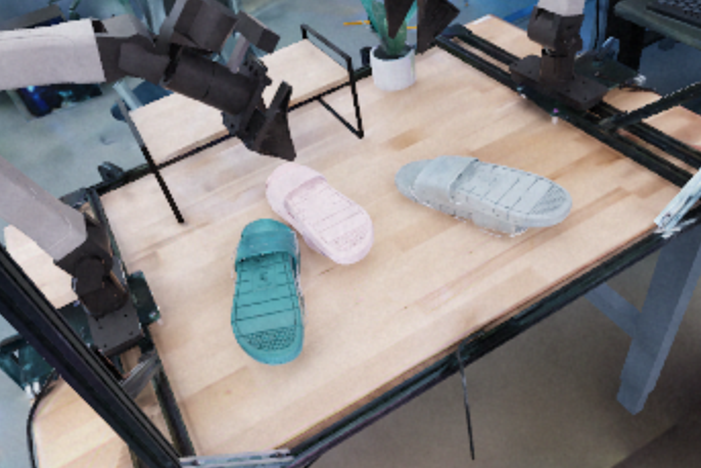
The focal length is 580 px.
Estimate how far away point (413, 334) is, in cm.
83.3
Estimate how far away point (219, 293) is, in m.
0.954
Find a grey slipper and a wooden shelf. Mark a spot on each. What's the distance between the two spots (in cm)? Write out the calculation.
Grey slipper: at (428, 178), depth: about 97.9 cm
Wooden shelf: at (166, 137), depth: about 103.6 cm
Offset in the image plane: about 46.6 cm
Depth offset = 103.6 - 97.9 = 5.7 cm
Straight-line distance = sqrt(offset in the image plane^2 + depth offset^2) = sqrt(46.6^2 + 5.7^2) = 46.9 cm
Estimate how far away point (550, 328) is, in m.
1.791
